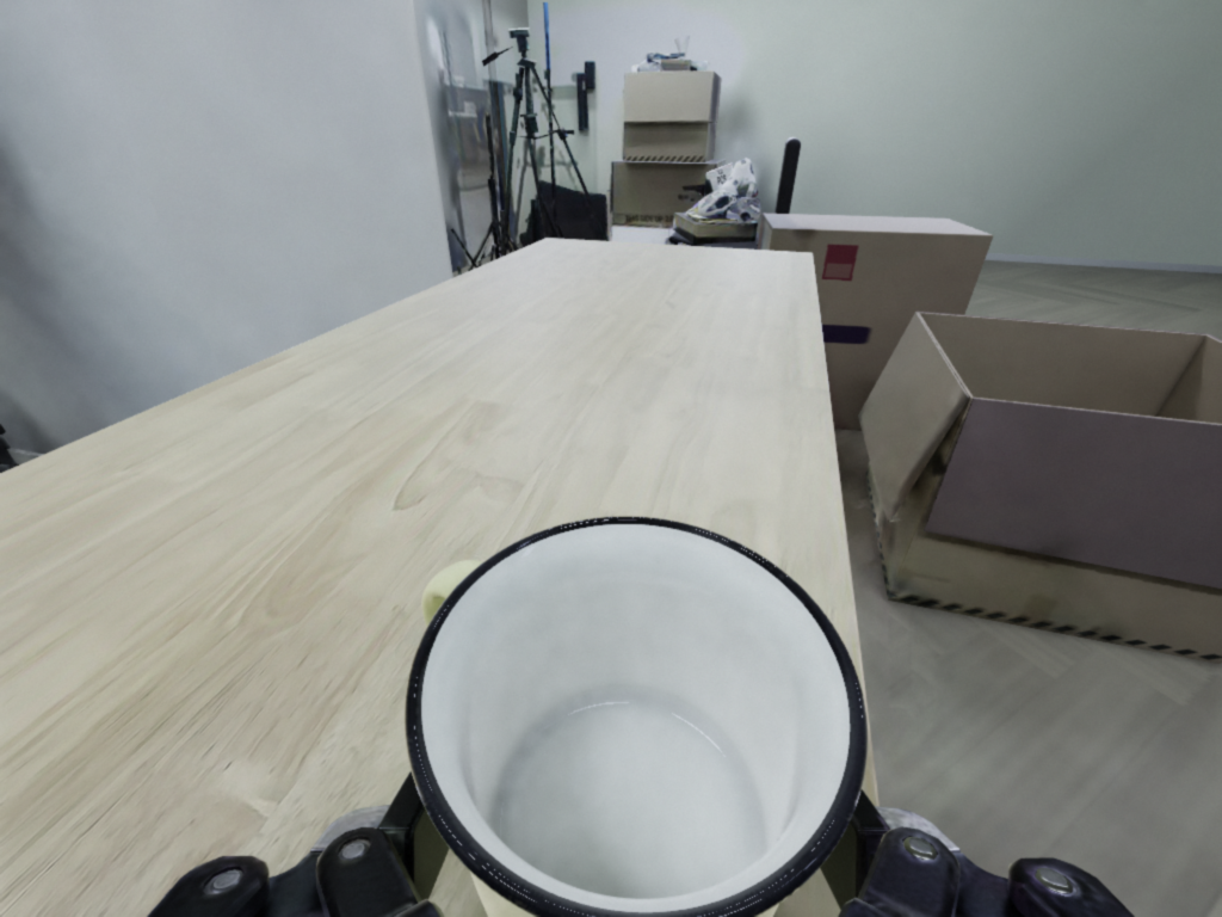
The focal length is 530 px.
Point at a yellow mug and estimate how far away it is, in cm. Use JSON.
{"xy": [635, 687], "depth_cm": 18.7}
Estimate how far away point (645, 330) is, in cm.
58.1
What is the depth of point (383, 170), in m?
1.578
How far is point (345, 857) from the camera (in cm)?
8.9
